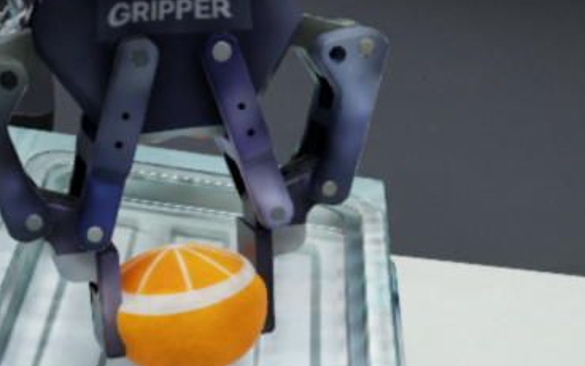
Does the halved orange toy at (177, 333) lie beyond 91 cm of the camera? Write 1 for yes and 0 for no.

0

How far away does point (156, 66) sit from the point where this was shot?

37.7 cm

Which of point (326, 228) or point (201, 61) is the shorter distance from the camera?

point (201, 61)

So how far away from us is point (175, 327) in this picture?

39.0 cm

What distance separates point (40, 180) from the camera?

51.7 cm

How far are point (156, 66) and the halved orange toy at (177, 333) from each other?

8.4 cm

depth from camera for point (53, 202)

38.7 cm

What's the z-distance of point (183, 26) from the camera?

38.1 cm

